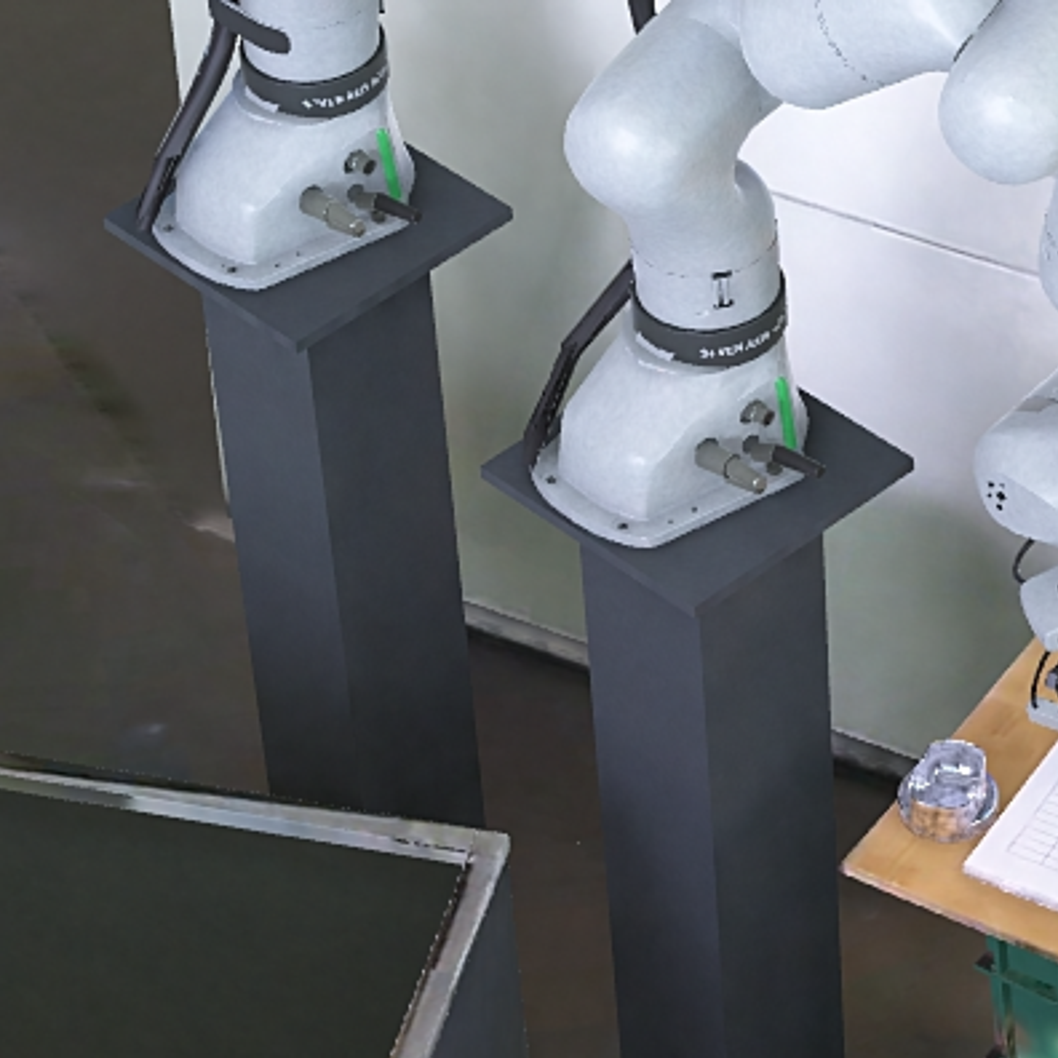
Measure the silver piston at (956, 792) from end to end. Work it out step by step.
Real size ≈ 7.9 cm
Edges: (898, 792), (999, 792)
Size in the image = 999 - 898 = 101 px
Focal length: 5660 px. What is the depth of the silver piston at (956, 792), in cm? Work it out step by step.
Depth = focal length * real size / size in the image = 5660 * 7.9 / 101 = 442.7 cm
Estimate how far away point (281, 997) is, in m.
4.632
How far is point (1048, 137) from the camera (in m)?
3.904
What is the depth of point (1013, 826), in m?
4.433
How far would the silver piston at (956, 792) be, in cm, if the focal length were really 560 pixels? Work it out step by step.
Depth = focal length * real size / size in the image = 560 * 7.9 / 101 = 43.8 cm
